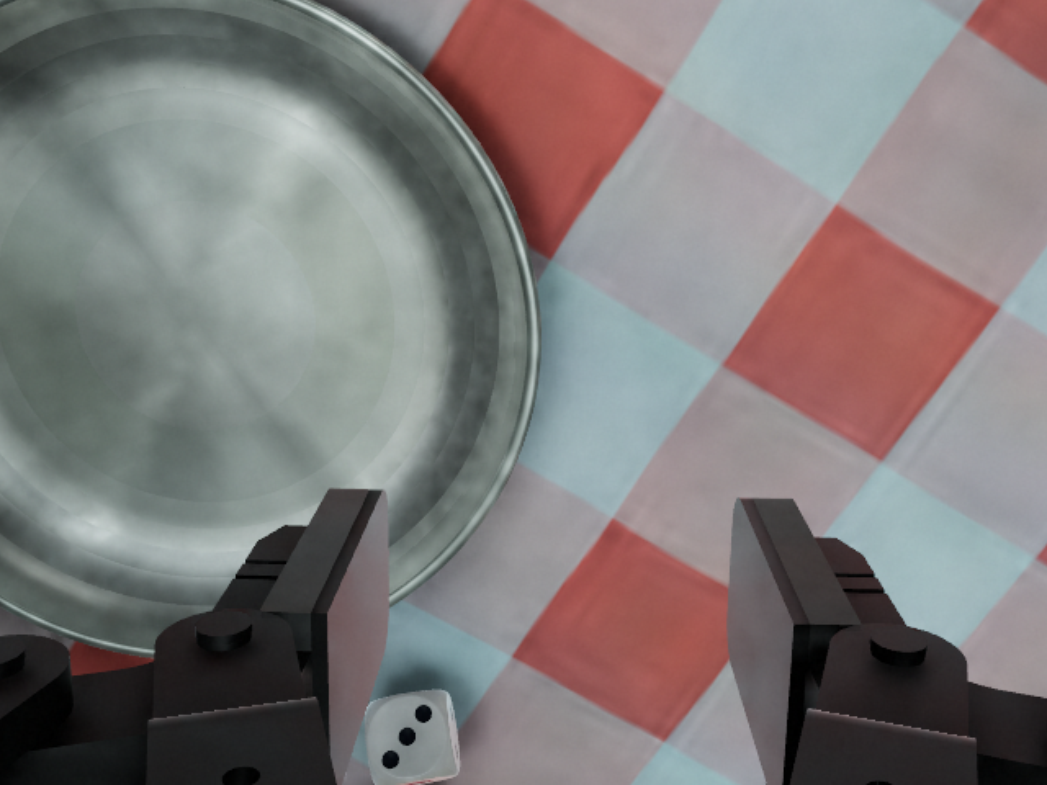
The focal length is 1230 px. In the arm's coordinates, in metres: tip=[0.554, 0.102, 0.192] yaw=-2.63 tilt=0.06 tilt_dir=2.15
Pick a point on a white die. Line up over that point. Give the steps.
White die: at (408, 738)
Going straight down, the gripper lands at: (558, 337)
Error right in the picture ≈ -0.029 m
Error up in the picture ≈ -0.081 m
Picture right, in the arm's axes = (cos(yaw), sin(yaw)) = (cos(-2.63), sin(-2.63)) = (-0.872, -0.490)
Picture up, in the arm's axes = (-sin(yaw), cos(yaw)) = (0.490, -0.872)
Move = error right * picture right + error up * picture up = -0.029 * (-0.872, -0.490) + (-0.081) * (0.490, -0.872) = (-0.014, 0.085) m
Target = tip + move = (0.554, 0.102) + (-0.014, 0.085) = (0.540, 0.187) m
Length of the move = sqrt((-0.014)^2 + 0.085^2) = 0.086 m
Lined up to begin with (within 0.02 m)? 0.086 >= 0.02, so no
